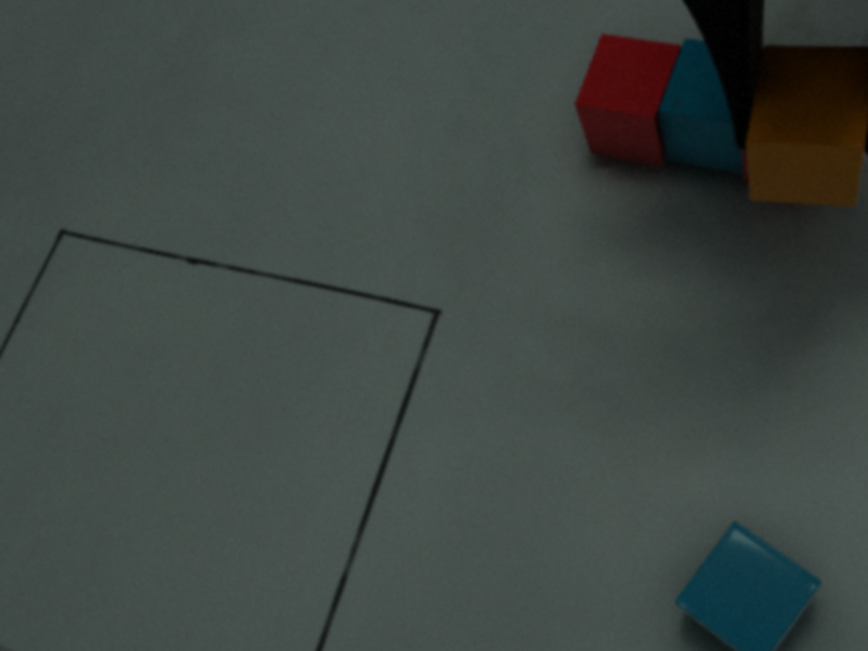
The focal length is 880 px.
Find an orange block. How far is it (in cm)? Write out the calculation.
Position in the image: (796, 110)
Endpoints: (750, 114), (867, 131)
Apparent size = √((867 - 750)² + (131 - 114)²) = 118 px
Real size ≈ 4.0 cm
Distance from the camera = focal length × real size / apparent size = 880 × 4.0 / 118 = 29.8 cm
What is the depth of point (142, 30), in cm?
53.7
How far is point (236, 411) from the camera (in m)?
0.450
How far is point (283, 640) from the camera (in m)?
0.411
